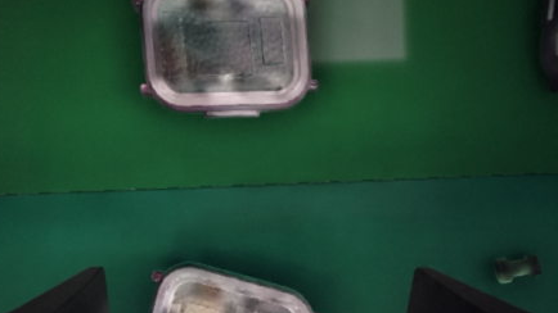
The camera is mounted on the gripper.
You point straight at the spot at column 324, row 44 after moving 22 millimeters right and 27 millimeters up.
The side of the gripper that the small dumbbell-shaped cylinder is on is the right.
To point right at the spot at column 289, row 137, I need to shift 12 millimeters right and 3 millimeters up.
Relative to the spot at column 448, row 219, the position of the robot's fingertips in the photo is lower.
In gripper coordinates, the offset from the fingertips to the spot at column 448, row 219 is 59 millimeters right, 17 millimeters down and 60 millimeters forward.
